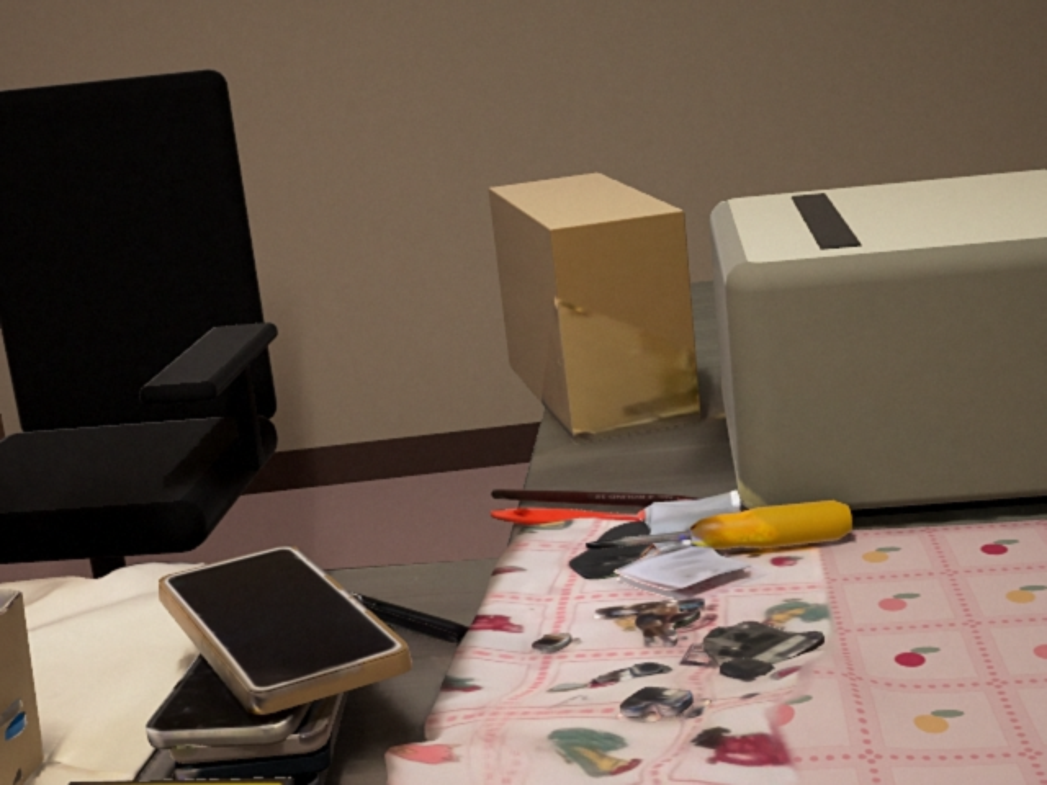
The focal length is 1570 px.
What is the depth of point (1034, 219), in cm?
97.0
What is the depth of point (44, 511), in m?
2.06
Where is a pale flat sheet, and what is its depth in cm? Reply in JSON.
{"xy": [661, 565], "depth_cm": 91.9}
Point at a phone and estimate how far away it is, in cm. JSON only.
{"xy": [314, 643], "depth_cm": 76.2}
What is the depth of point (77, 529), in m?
2.03
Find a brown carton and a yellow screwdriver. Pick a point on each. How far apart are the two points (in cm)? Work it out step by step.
Brown carton: pixel (581, 311), depth ≈ 116.9 cm
Yellow screwdriver: pixel (761, 527), depth ≈ 93.1 cm
Offset in the image plane ≈ 17.2 cm
Depth offset = 116.9 - 93.1 = 23.8 cm
Straight-line distance = √(offset in the image plane² + depth offset²) = √(17.2² + 23.8²) = 29.4 cm
